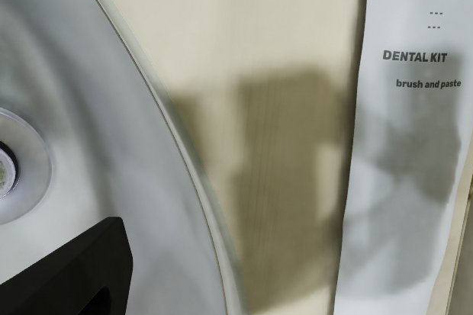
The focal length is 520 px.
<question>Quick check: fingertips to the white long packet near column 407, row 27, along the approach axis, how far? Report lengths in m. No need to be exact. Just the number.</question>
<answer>0.03</answer>
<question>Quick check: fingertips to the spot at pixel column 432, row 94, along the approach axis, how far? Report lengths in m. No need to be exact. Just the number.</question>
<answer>0.03</answer>
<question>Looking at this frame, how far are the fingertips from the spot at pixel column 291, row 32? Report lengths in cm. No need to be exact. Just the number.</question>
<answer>4</answer>
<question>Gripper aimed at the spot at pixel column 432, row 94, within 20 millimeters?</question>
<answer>no</answer>
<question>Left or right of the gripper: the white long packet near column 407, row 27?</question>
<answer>right</answer>
